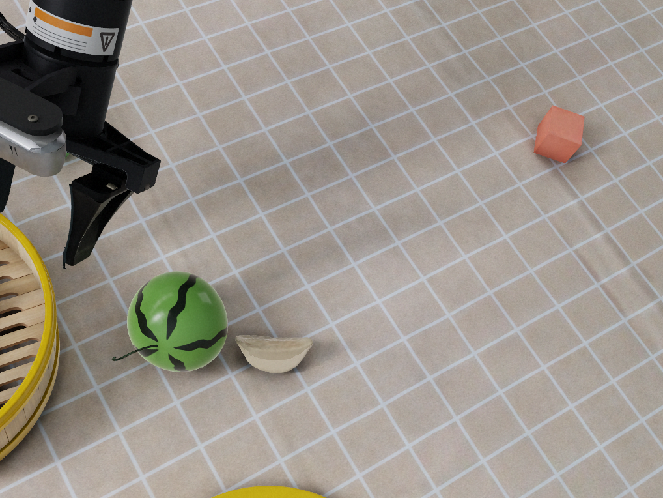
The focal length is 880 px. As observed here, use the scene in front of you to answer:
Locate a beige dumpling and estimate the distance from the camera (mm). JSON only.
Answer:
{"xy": [282, 359], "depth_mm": 683}

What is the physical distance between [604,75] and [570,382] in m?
0.353

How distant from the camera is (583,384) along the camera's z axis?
741 mm

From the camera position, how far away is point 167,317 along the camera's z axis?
2.052 feet

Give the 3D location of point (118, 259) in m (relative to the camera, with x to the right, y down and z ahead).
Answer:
(-0.175, 0.008, 0.720)

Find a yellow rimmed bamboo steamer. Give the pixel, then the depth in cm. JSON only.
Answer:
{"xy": [35, 286], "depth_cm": 66.7}

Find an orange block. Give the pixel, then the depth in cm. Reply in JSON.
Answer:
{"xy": [560, 127], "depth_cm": 82.8}

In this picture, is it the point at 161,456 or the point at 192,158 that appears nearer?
the point at 161,456

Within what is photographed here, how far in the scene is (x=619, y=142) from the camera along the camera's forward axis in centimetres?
87.7

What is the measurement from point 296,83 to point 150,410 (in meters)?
0.346

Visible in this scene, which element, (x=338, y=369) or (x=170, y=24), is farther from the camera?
(x=170, y=24)

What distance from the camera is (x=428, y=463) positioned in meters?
0.684

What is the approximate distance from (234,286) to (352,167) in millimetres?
165

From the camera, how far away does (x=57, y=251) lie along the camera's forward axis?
0.714 m

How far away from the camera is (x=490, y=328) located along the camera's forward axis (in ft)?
2.464

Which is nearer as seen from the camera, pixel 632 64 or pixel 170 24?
pixel 170 24

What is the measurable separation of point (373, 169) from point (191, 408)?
28.0 cm

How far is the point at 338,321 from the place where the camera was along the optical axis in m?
0.729

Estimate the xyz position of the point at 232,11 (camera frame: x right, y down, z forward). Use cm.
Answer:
(-9.8, -23.5, 87.0)

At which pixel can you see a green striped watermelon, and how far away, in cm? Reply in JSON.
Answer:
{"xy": [189, 339], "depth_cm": 63.0}

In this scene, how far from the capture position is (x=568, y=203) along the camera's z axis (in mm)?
828
